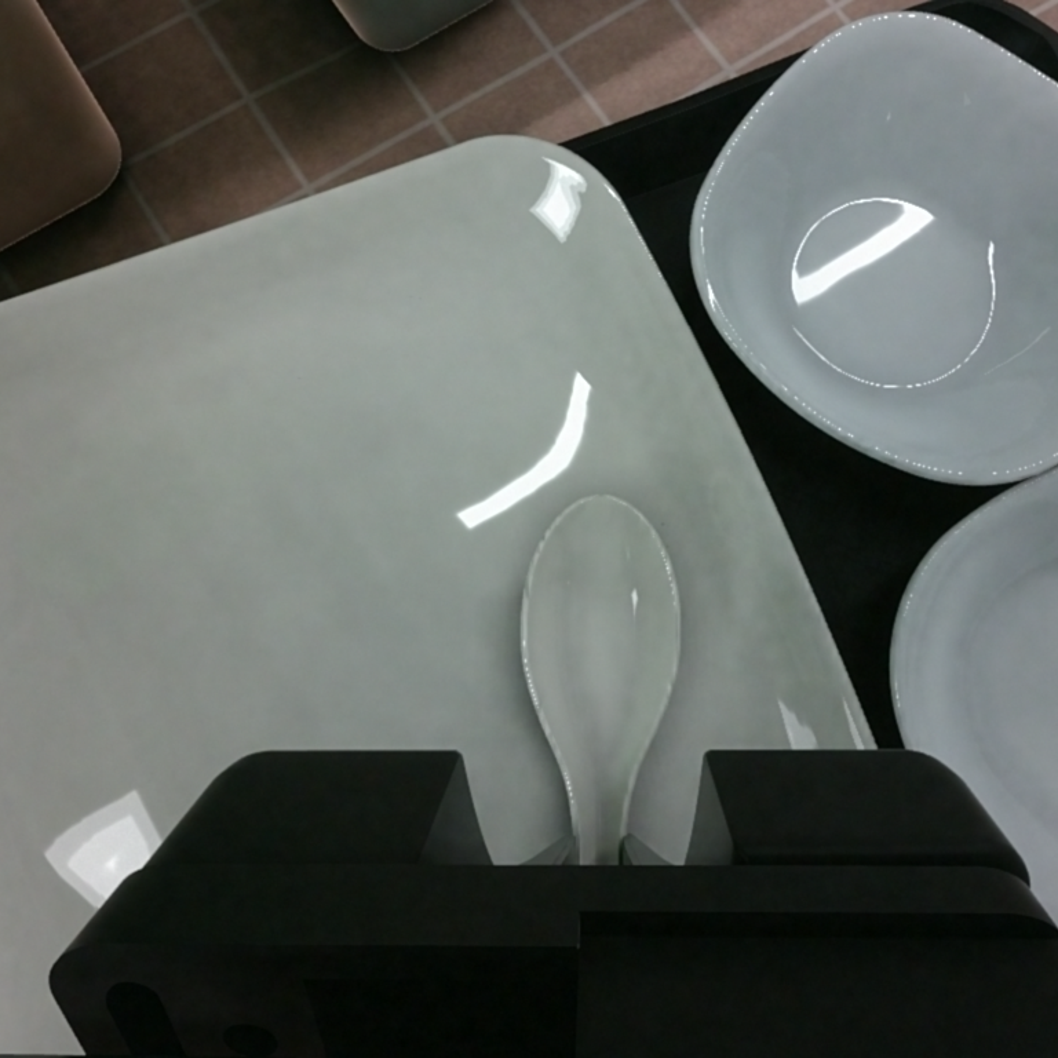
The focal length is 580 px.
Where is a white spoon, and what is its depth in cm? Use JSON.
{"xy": [613, 580], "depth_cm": 15.4}
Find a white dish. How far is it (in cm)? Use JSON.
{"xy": [970, 185], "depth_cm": 18.4}
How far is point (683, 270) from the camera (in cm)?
18.6
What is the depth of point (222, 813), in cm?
4.2
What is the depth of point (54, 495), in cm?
16.1
